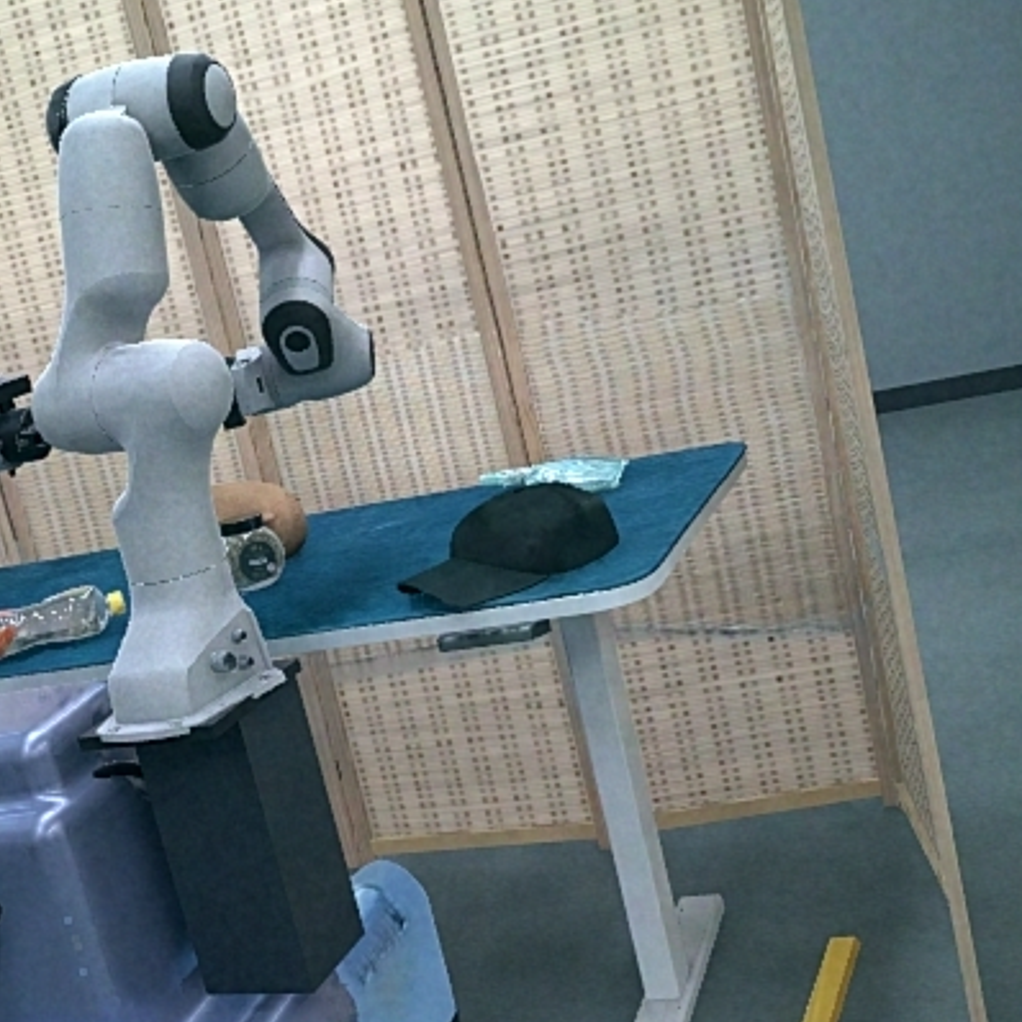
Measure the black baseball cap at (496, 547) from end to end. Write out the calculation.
Physical size ≈ 27.4 cm
Edges: (397, 587), (605, 504)
Size in pixels = √((605 − 397)² + (587 − 504)²) = 224 px
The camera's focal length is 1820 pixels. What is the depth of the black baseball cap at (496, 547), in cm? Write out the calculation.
Distance from the camera = focal length × physical size ÷ size in pixels = 1820 × 27.4 ÷ 224 = 222.6 cm
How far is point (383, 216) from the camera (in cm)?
302.9
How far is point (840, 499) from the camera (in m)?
2.955
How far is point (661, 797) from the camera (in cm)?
318.2
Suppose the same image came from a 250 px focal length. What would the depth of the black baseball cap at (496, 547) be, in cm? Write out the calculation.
Distance from the camera = focal length × physical size ÷ size in pixels = 250 × 27.4 ÷ 224 = 30.6 cm
